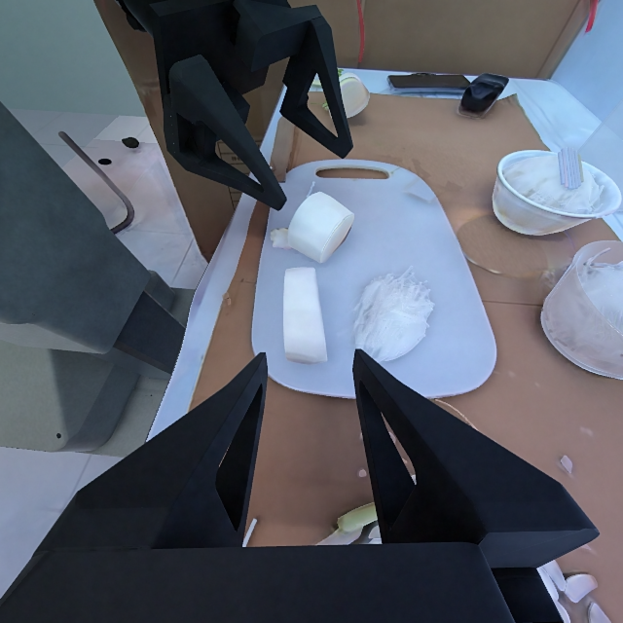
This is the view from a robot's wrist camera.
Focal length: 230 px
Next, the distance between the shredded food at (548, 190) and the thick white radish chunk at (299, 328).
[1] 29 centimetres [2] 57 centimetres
1
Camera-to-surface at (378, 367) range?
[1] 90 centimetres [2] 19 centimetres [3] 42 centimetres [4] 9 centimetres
4
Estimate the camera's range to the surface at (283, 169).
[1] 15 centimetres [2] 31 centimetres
2
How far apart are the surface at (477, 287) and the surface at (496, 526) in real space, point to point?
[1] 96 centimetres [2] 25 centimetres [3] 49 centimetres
2
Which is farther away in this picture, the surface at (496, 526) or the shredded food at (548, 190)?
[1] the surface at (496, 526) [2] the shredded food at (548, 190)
2
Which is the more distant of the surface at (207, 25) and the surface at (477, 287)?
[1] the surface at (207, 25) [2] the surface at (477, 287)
2
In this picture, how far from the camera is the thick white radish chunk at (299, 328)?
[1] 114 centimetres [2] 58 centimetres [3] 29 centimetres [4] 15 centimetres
4
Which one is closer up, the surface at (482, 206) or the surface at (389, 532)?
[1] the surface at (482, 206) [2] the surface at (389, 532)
2
